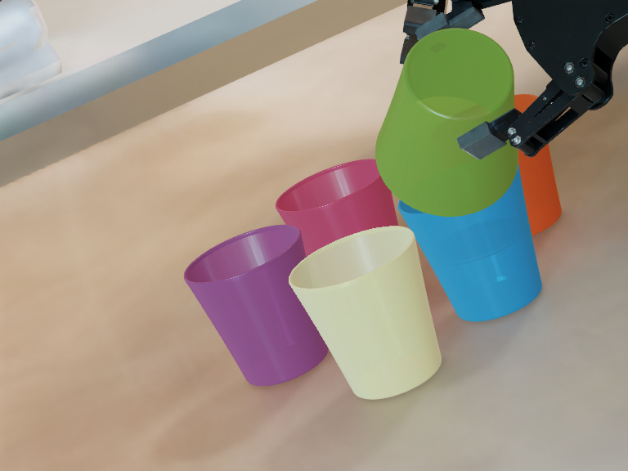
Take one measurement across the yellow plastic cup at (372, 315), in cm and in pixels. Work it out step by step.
Actual span ≈ 6.6 cm
Edges: (323, 340), (425, 289)
Apparent span = sqrt((425 - 323)^2 + (340 - 289)^2) = 114 px
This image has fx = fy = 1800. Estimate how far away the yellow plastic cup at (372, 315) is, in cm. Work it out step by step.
Distance = focal length * actual span / apparent span = 1800 * 6.6 / 114 = 104.2 cm
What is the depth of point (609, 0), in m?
0.87
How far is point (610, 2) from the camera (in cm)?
87.2
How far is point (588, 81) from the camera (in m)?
0.87
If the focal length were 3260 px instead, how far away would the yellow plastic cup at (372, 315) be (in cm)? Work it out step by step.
Distance = focal length * actual span / apparent span = 3260 * 6.6 / 114 = 188.7 cm
